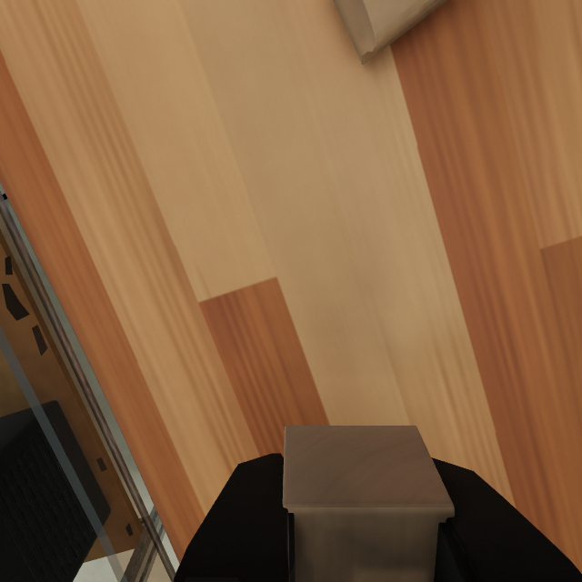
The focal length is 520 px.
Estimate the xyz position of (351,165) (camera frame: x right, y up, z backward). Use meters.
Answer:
(0.020, 0.042, -0.176)

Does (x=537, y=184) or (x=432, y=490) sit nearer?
(x=432, y=490)

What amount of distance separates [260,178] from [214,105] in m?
0.028

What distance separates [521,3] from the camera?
0.163 m

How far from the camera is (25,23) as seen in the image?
0.168 m

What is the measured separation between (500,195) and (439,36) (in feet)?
0.181

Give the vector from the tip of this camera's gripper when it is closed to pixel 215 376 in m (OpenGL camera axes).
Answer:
(-0.042, 0.013, -0.086)

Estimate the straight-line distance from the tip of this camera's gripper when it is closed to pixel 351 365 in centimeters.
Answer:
8.6

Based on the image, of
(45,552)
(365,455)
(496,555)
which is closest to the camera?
(496,555)

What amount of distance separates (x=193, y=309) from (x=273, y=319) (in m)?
0.029

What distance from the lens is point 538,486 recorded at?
0.205 m

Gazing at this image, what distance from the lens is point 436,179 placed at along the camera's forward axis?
17.7cm

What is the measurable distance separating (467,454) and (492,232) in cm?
8.6

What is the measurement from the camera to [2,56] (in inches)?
6.74

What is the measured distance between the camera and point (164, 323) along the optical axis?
7.59 inches

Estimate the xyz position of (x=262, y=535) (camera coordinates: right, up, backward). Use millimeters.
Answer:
(-4, -38, -81)

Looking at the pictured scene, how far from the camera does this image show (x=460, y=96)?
0.170m

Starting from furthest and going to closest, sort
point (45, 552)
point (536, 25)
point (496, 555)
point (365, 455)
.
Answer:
point (45, 552) → point (536, 25) → point (365, 455) → point (496, 555)

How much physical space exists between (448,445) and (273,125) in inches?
5.32

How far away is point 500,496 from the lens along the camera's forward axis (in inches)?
3.71

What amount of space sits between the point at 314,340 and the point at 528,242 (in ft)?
0.270

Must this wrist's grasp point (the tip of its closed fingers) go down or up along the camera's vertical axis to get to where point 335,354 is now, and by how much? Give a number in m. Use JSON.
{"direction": "up", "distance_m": 0.022}

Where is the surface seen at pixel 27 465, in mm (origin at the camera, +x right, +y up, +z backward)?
(-263, -174, -523)

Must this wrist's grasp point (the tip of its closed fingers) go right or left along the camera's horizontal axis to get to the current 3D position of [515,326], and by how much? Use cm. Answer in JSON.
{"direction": "right", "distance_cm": 6.8}

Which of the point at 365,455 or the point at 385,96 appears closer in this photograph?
the point at 365,455

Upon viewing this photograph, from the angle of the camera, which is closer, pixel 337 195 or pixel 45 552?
pixel 337 195

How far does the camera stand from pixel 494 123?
0.563ft
